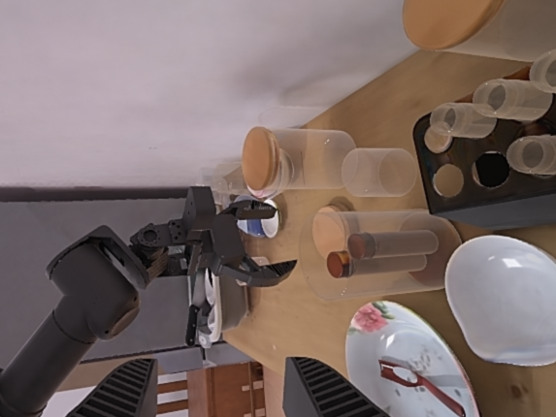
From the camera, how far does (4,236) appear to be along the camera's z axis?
0.950 metres

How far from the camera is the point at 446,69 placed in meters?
0.471

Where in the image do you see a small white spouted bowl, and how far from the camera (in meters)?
(496,283), 0.435 meters

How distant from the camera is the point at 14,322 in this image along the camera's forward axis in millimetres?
938

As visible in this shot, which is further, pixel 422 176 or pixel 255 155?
pixel 255 155

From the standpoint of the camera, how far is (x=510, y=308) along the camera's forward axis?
0.426 meters

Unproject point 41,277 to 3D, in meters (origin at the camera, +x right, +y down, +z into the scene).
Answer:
(-0.721, 0.212, 0.986)

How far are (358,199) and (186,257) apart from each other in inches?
11.48

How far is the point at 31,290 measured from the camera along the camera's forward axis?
97.0 centimetres

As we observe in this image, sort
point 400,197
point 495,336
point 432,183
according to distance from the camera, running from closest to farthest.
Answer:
point 432,183 → point 495,336 → point 400,197

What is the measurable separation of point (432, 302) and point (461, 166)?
0.209 m

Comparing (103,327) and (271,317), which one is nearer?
(103,327)

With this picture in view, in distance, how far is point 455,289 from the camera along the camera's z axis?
1.461 ft

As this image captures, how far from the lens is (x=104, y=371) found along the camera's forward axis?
1040 mm

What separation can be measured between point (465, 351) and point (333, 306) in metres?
0.238

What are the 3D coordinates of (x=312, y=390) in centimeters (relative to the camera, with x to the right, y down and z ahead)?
(0.9, 6.1, 13.3)

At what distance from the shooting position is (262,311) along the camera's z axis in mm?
941

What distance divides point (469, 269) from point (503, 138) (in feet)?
0.529
